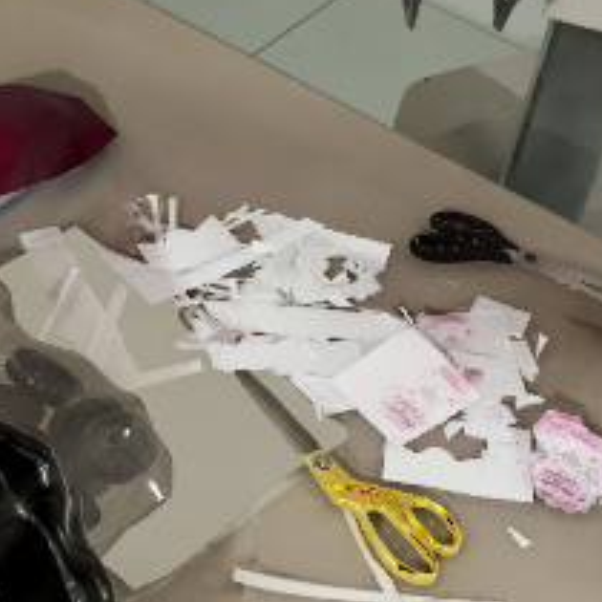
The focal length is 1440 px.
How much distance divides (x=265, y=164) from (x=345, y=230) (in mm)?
117

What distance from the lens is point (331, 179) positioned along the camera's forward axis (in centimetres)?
143.2

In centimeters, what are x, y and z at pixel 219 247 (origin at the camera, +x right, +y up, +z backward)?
(-7.5, 4.9, -132.6)

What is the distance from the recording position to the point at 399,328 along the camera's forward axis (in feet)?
4.23

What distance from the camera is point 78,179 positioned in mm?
1372

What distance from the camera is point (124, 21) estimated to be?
1.58m

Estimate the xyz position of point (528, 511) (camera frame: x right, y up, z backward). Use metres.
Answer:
(0.183, -0.169, -1.163)

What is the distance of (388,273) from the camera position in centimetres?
134.3

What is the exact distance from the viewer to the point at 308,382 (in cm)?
122.5

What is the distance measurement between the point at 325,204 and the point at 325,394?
25.1 centimetres

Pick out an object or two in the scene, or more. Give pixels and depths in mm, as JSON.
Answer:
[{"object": "white scrap", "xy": [190, 245], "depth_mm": 1321}]

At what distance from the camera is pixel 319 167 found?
144.3 centimetres

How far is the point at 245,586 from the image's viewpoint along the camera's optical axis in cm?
107.0
